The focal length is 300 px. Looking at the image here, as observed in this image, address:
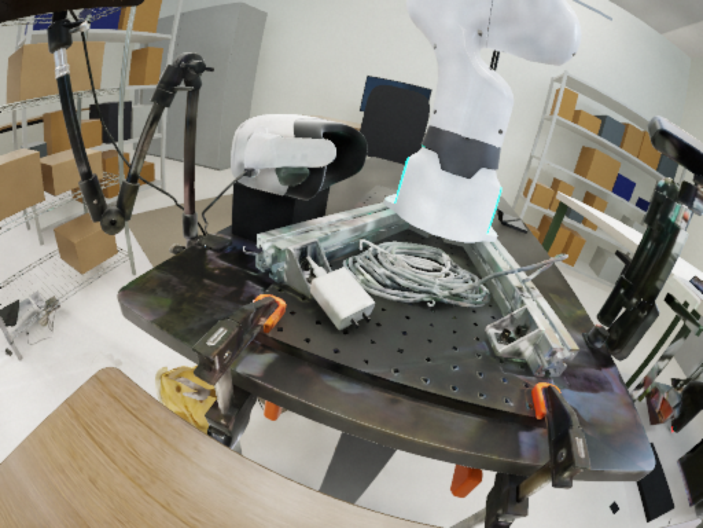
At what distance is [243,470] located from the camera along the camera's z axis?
5.89 inches

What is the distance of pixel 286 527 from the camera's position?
124 millimetres

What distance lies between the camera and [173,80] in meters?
0.238

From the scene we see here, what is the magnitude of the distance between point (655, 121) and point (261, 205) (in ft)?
1.570

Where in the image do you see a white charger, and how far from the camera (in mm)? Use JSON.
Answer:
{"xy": [339, 304], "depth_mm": 253}

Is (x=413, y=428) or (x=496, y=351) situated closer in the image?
(x=413, y=428)

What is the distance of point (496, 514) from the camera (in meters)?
0.175

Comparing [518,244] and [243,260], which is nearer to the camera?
[243,260]

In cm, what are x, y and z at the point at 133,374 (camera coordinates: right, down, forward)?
(-78.3, 39.8, 84.7)

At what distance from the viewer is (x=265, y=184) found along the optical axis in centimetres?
30.5

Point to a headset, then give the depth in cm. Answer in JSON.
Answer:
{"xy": [275, 158], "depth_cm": 28.2}

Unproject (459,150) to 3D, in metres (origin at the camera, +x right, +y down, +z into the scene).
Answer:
(0.137, -0.144, 0.352)

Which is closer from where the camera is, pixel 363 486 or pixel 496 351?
pixel 496 351

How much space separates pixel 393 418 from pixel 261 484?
0.345ft

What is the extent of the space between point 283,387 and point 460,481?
0.264 m

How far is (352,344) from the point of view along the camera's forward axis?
248 millimetres

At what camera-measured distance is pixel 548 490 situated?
71.5cm

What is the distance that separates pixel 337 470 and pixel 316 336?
299mm

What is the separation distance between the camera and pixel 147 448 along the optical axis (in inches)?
5.48
